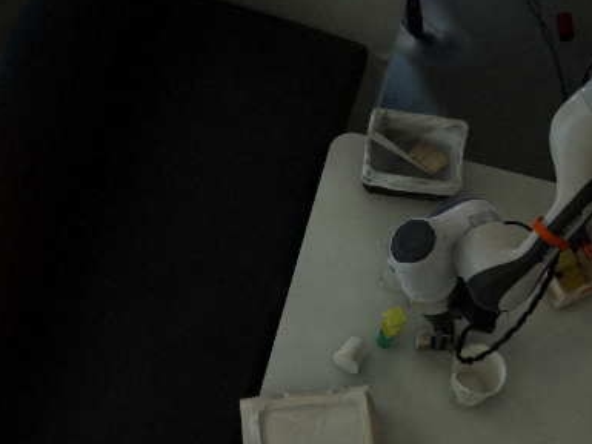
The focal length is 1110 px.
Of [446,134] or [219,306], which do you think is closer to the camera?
[446,134]

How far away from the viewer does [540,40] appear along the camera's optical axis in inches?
120.94

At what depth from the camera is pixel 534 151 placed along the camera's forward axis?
115.14 inches

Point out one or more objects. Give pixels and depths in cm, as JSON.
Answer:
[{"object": "white takeout container", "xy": [329, 429], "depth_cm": 176.7}, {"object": "small white cylinder", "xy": [352, 349], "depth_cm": 186.1}]

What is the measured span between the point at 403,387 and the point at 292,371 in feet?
0.63

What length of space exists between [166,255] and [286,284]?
0.25 meters

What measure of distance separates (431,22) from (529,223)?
119.4cm

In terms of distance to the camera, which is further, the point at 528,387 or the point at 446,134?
the point at 446,134

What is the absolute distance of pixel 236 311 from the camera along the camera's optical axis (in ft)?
7.23

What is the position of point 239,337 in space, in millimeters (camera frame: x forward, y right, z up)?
(2181, -112, -228)

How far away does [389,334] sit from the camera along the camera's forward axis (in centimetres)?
184.5

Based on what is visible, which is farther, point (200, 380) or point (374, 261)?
point (200, 380)

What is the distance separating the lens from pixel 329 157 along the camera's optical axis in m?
2.07

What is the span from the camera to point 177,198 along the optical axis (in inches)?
90.54

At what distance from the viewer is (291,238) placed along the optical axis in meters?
2.28

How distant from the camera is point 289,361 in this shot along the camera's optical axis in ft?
6.21

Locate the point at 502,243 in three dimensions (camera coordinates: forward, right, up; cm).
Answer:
(159.9, 29.9, -3.1)

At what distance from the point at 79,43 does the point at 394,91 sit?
42.76 inches
